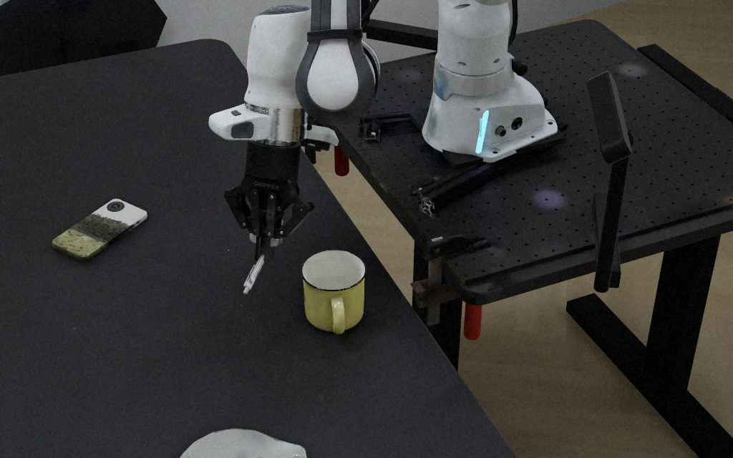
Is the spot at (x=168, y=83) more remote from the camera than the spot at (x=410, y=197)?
yes
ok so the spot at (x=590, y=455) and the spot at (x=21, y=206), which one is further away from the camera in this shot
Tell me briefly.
the spot at (x=590, y=455)
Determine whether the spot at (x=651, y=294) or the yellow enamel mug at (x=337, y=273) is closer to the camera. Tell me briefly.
Looks like the yellow enamel mug at (x=337, y=273).
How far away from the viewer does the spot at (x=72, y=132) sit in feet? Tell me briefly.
7.3 ft from the camera.
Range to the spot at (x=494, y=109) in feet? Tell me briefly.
Close to 6.4 ft.
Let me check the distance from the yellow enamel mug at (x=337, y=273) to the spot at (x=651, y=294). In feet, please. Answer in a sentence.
It's about 4.6 ft.
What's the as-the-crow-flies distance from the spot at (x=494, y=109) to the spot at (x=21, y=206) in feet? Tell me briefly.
Looks like 2.6 ft.
